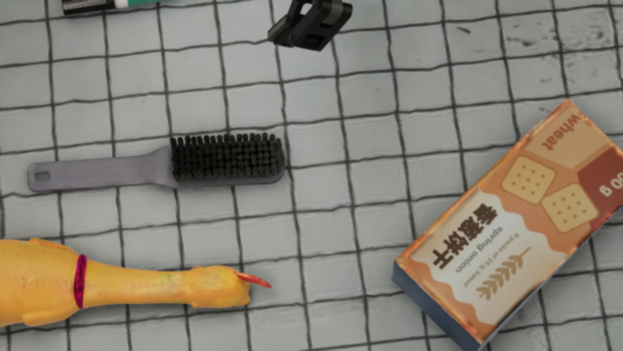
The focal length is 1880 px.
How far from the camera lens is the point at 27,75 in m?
1.573

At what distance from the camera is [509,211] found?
1.490 meters

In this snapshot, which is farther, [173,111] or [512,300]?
[173,111]

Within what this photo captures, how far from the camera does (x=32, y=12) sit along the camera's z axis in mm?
1591

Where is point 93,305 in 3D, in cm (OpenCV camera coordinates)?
(-17.3, 10.3, 149.2)

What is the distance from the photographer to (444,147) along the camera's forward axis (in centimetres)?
155.9

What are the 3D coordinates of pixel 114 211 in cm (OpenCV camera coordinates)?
(-16.1, 2.9, 153.6)

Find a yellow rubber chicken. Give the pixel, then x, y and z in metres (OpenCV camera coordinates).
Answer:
[47, 268], at (-0.207, 0.073, 1.472)

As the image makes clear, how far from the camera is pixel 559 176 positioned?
150.0cm

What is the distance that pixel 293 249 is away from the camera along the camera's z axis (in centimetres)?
152.7

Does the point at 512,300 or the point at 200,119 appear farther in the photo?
the point at 200,119

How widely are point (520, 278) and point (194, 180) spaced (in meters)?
0.277

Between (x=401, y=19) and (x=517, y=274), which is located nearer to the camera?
(x=517, y=274)

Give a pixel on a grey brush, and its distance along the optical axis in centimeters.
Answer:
(184,174), 151.6 centimeters

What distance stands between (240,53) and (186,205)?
0.141m

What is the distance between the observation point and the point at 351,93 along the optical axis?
5.156 ft

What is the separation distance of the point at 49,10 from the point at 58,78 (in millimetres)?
62

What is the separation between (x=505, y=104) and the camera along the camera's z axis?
157.0 cm

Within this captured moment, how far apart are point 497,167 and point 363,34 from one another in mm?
177
